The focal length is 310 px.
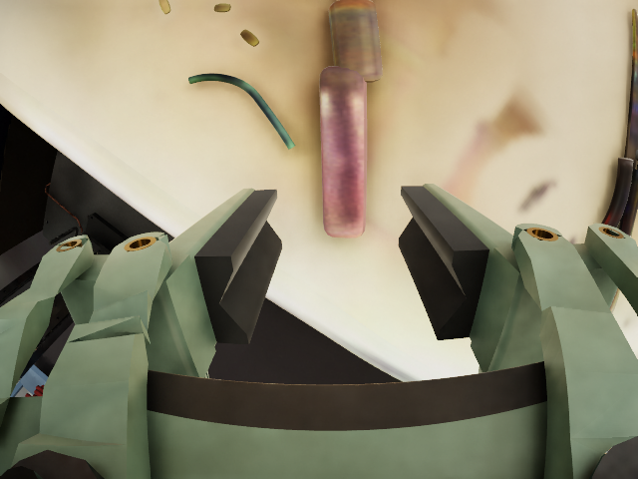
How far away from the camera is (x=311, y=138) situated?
12.6 cm

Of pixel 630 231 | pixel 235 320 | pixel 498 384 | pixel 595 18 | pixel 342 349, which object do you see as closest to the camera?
pixel 498 384

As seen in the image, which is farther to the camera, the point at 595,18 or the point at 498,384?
the point at 595,18

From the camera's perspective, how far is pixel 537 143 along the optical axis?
119mm

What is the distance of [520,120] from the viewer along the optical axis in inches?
4.55

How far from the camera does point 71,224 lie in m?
0.660

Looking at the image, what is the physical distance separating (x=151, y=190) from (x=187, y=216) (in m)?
0.024

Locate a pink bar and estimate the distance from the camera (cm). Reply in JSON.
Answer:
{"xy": [350, 176], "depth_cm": 12.2}

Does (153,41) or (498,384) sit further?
(153,41)

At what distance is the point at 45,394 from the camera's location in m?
0.017

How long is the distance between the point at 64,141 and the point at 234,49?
0.363 feet

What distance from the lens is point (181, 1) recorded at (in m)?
0.102

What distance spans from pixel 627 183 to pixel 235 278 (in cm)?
19.7

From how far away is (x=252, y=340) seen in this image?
1.225m

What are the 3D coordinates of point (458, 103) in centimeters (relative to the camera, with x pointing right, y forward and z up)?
(5.9, 11.6, 5.8)

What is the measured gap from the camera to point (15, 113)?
4.70 inches

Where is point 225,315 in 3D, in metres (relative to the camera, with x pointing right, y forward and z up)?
(-0.019, 0.061, -0.016)

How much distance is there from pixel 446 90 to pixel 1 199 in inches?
37.07
